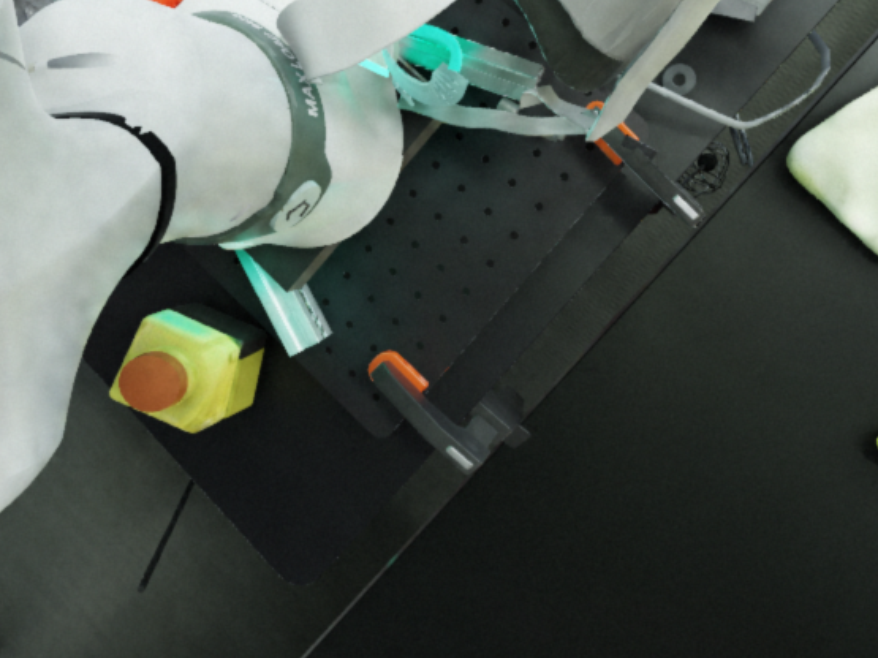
width of the emergency stop button: 10.1 centimeters
